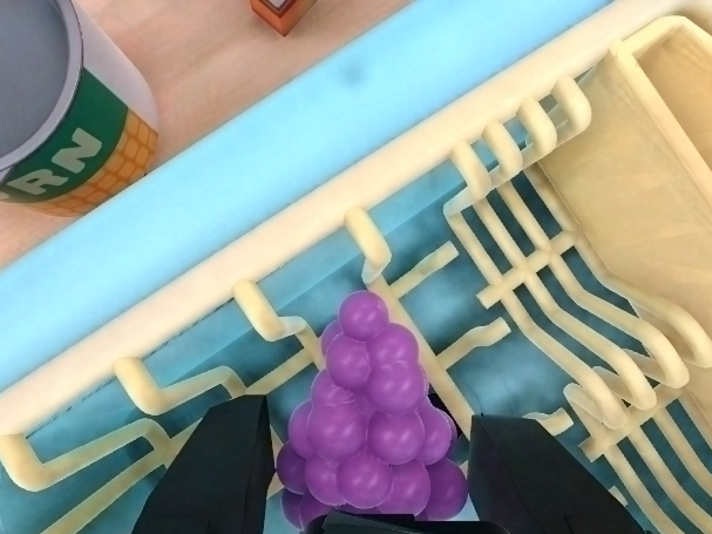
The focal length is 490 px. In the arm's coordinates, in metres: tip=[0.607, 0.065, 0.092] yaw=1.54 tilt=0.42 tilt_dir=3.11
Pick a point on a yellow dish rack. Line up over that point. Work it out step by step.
Yellow dish rack: pixel (639, 220)
Going straight down, the gripper lands at: (368, 433)
Error right in the image ≈ 0.058 m
Error up in the image ≈ 0.052 m
Image right, in the arm's axes = (cos(yaw), sin(yaw)) = (cos(1.54), sin(1.54)) = (0.031, 1.000)
Image up, in the arm's axes = (-sin(yaw), cos(yaw)) = (-1.000, 0.031)
Move = error right × image right + error up × image up = 0.058 × (0.031, 1.000) + 0.052 × (-1.000, 0.031) = (-0.050, 0.060) m
New position = tip + move = (0.607, 0.065) + (-0.050, 0.060) = (0.557, 0.125) m
Length of the move = √((-0.050)² + 0.060²) = 0.078 m
Lined up before the move (within 0.02 m)? 0.078 ≥ 0.02, so no
